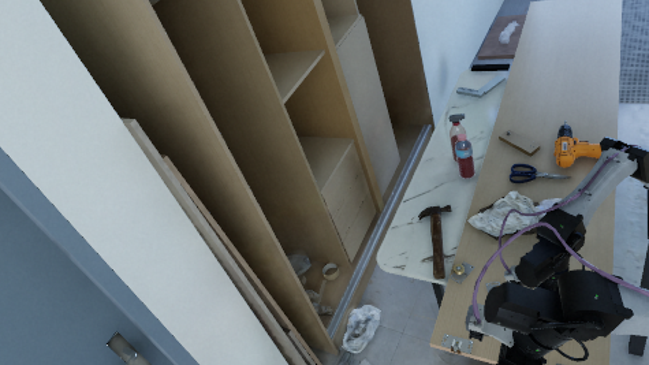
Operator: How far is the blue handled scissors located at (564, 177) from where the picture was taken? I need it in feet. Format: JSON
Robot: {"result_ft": 5}
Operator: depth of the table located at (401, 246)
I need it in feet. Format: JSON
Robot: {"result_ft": 5}
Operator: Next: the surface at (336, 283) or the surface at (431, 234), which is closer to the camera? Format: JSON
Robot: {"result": "surface at (431, 234)"}
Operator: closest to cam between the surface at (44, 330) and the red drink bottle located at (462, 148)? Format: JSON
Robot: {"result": "surface at (44, 330)"}
